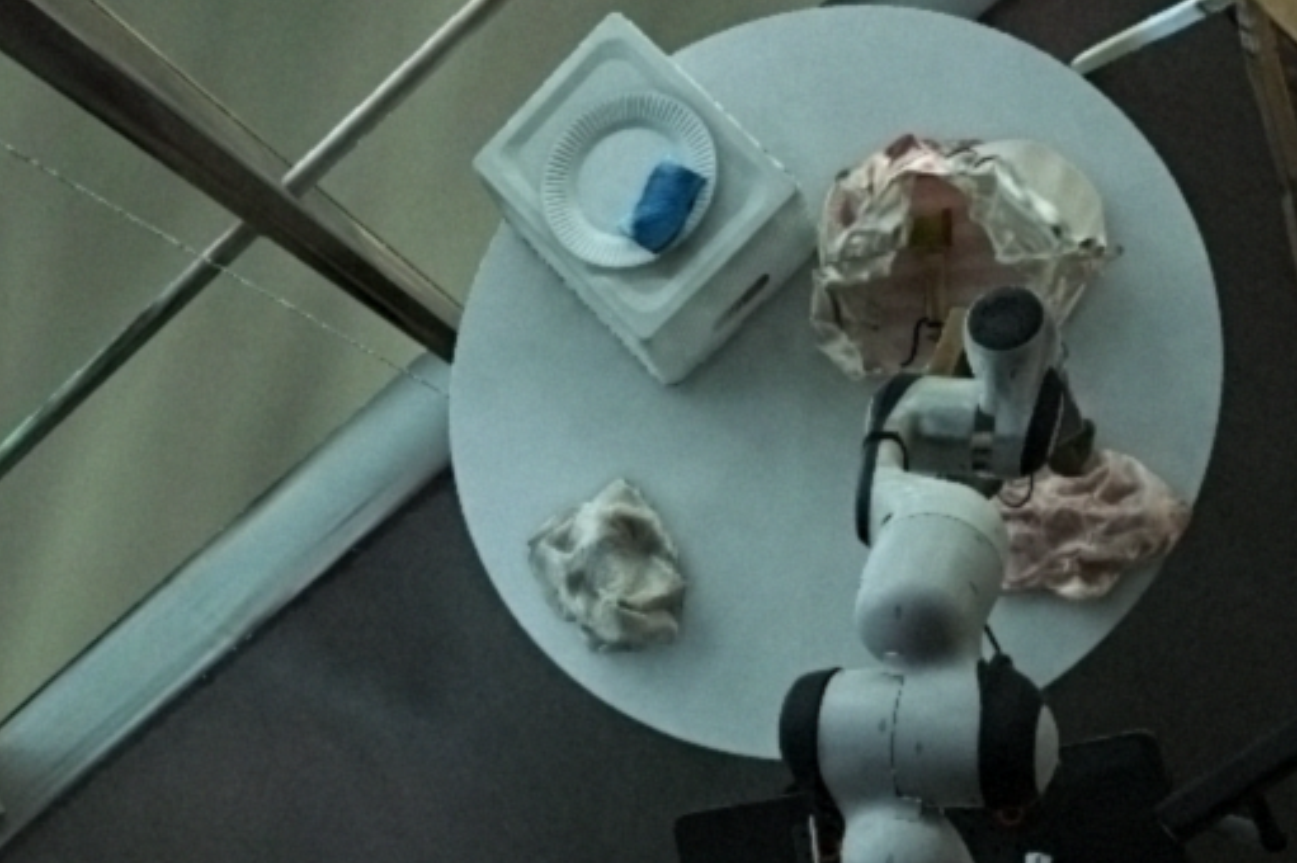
Measure the width of the white plate at column 610, row 138 from the image. Report lengths in m. -> 0.22 m.
In this picture, how far from the camera is the white plate at column 610, row 138? Report lengths in m. -> 1.59 m.
What's the actual width of the white box? Report lengths in m. -> 0.40 m.
Say the depth of the white box. Report lengths in m. -> 1.56 m.
